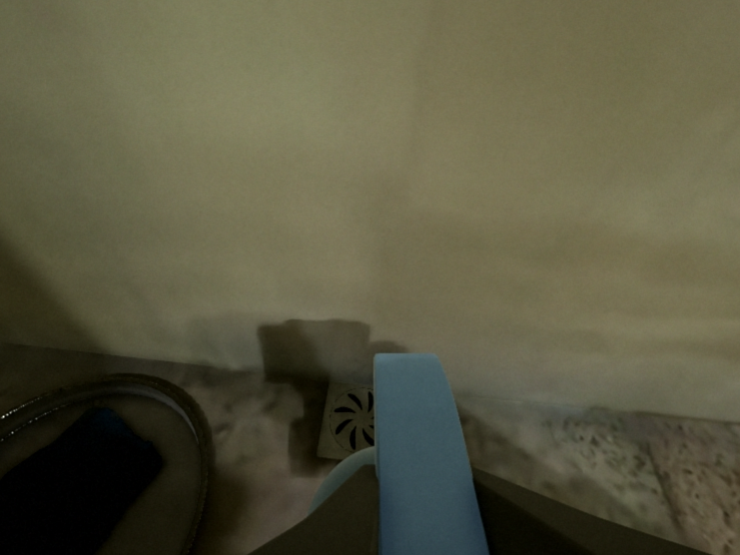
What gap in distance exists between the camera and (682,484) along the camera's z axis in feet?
1.314

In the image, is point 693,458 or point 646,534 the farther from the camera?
point 693,458

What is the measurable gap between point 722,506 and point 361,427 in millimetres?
412

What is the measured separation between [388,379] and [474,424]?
42.0 cm

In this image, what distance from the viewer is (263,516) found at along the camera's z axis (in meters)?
0.356

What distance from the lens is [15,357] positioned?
0.447 m

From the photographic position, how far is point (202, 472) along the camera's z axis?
1.154 feet

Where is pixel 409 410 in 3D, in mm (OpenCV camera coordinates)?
(7, 24, 63)

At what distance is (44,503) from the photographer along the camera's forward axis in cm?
33.9

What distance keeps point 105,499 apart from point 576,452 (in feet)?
1.686

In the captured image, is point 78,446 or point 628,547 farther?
point 78,446

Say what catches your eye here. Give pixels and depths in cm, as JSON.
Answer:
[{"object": "round basin", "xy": [151, 510], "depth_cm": 34.8}]

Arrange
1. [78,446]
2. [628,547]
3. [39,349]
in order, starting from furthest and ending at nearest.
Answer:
[39,349] → [78,446] → [628,547]

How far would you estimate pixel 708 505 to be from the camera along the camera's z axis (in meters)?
0.388

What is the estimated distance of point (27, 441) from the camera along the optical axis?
38.1 centimetres

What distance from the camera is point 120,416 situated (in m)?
0.406

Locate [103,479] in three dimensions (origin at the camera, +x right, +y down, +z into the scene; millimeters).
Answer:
(-272, 207, 356)

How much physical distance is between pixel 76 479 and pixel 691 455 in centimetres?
69.3
